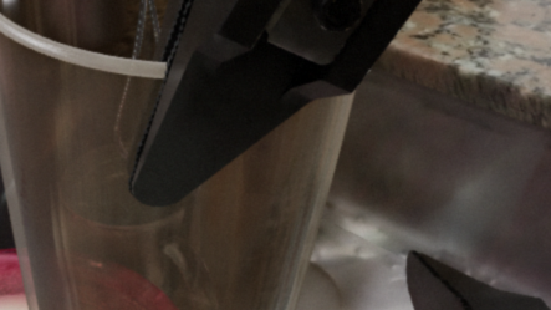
Of the spot at (376, 229) and the spot at (193, 3), is the latter farther from the camera?

no

How far apart are the spot at (545, 147) and the spot at (255, 84) in real space, point to point?

36.7 cm

distance camera the spot at (396, 270)

48.6 cm

I'd like to know how much farther the spot at (398, 257) is than the spot at (545, 147) from where the camera is.

6.5 cm

Guess how far the spot at (472, 258) is from the lens.

48.5 cm

distance from camera to the spot at (255, 84)?

9.8 cm

